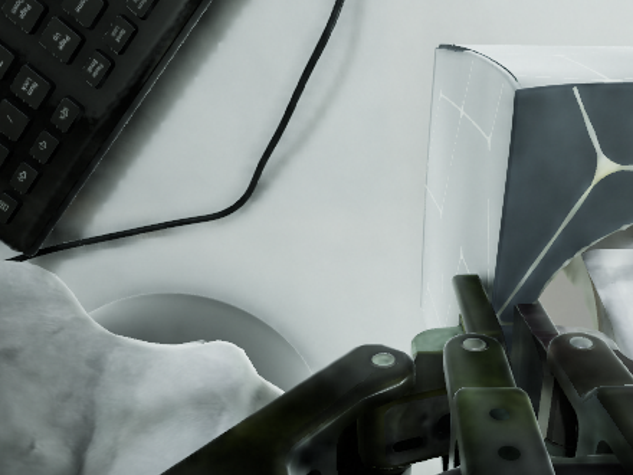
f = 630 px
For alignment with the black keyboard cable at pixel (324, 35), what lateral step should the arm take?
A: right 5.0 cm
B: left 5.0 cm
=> B
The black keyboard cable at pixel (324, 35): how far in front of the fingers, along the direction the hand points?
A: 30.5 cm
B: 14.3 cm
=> B
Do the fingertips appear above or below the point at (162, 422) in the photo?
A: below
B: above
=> B
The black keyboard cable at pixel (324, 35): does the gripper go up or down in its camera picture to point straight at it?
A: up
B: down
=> A
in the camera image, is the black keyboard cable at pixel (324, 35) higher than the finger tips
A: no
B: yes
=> B
